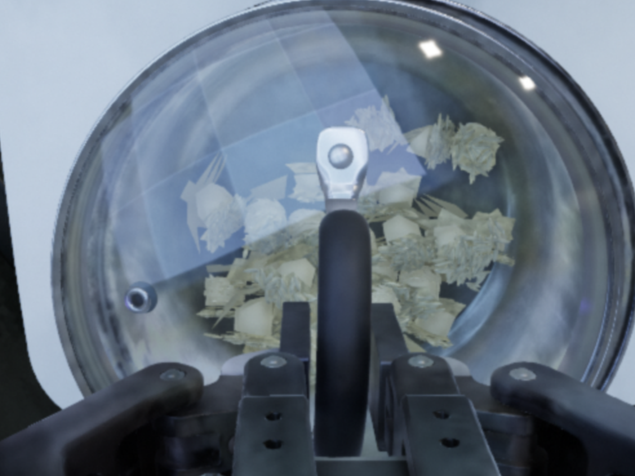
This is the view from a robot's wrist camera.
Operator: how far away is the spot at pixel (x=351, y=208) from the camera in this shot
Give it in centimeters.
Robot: The spot at pixel (x=351, y=208) lies at roughly 20.2 centimeters from the camera.
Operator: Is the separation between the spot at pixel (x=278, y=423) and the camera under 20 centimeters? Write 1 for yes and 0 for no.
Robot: 1
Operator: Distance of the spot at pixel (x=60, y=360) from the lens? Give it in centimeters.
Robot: The camera sees the spot at pixel (x=60, y=360) at a depth of 36.2 centimeters.
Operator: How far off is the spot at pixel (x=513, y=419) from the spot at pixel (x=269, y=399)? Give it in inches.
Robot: The distance separating the spot at pixel (x=269, y=399) and the spot at pixel (x=513, y=419) is roughly 1.9 inches.
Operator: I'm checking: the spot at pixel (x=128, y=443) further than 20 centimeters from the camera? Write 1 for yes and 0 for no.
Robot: 0
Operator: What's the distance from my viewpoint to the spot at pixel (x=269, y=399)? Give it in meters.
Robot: From where the picture was taken, the spot at pixel (x=269, y=399) is about 0.131 meters away.
